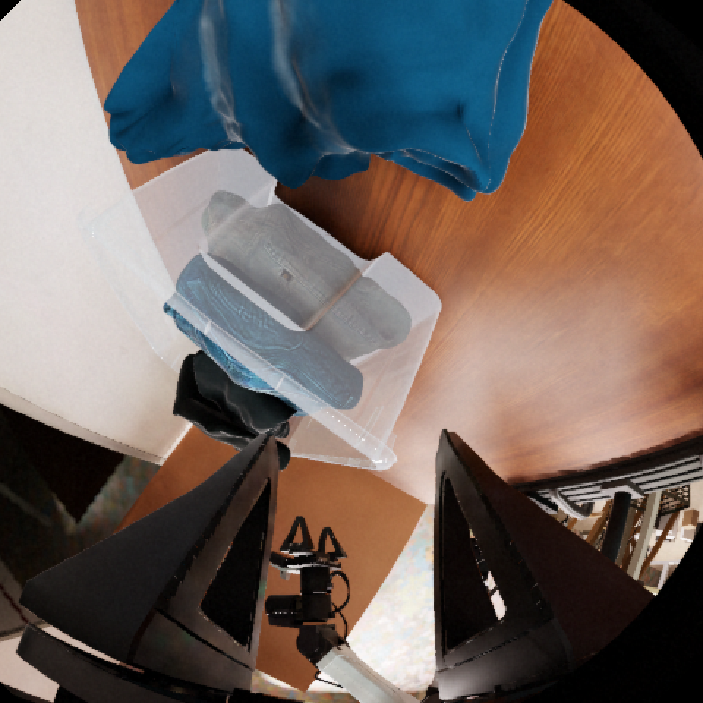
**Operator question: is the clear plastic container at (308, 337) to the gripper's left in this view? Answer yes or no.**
Yes.

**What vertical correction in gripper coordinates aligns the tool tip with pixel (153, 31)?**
Up 18.3 centimeters.

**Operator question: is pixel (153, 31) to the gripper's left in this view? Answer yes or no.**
Yes.

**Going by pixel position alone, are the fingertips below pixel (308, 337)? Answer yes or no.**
Yes.

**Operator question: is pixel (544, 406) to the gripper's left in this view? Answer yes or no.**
No.

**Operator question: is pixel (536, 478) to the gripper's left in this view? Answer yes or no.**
No.

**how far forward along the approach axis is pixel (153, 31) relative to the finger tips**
8.6 centimeters.

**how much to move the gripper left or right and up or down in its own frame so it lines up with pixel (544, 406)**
Right 19.2 centimeters, then down 10.0 centimeters.

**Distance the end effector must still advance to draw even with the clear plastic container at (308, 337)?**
9.9 centimeters.

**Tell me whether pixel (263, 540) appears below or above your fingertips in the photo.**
Below.

